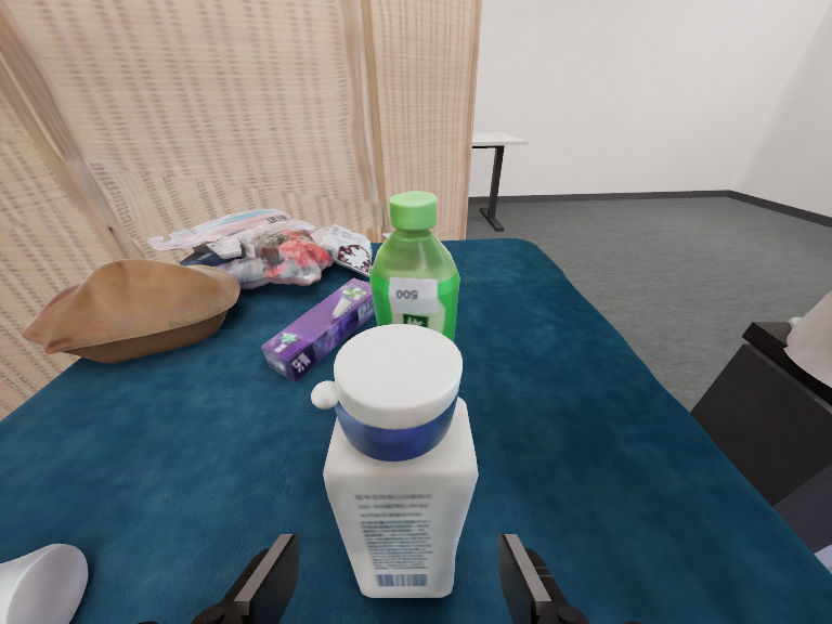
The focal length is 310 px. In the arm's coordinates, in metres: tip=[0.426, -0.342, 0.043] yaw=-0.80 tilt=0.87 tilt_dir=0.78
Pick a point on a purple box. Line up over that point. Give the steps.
Purple box: at (301, 350)
Spot straight below the gripper: (405, 613)
Offset right in the image ≈ -0.123 m
Offset up in the image ≈ 0.211 m
Image right, in the arm's axes = (cos(yaw), sin(yaw)) = (cos(-0.80), sin(-0.80)) = (0.697, -0.717)
Image up, in the arm's axes = (-sin(yaw), cos(yaw)) = (0.717, 0.697)
Move = offset right × image right + offset up × image up = -0.123 × (0.697, -0.717) + 0.211 × (0.717, 0.697) = (0.066, 0.235) m
Target = tip + move = (0.426, -0.342) + (0.066, 0.235) = (0.492, -0.107) m
Length of the move = √(0.066² + 0.235²) = 0.244 m
Lined up already (within 0.02 m)? 0.244 ≥ 0.02, so no
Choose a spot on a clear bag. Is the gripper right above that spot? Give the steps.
Clear bag: at (291, 261)
Spot straight below the gripper: (405, 613)
Offset right in the image ≈ -0.176 m
Offset up in the image ≈ 0.366 m
Image right, in the arm's axes = (cos(yaw), sin(yaw)) = (cos(-0.80), sin(-0.80)) = (0.697, -0.717)
Image up, in the arm's axes = (-sin(yaw), cos(yaw)) = (0.717, 0.697)
Move = offset right × image right + offset up × image up = -0.176 × (0.697, -0.717) + 0.366 × (0.717, 0.697) = (0.140, 0.381) m
Target = tip + move = (0.426, -0.342) + (0.140, 0.381) = (0.566, 0.039) m
Length of the move = √(0.140² + 0.381²) = 0.406 m
Lined up (within 0.02 m)? 0.406 ≥ 0.02, so no
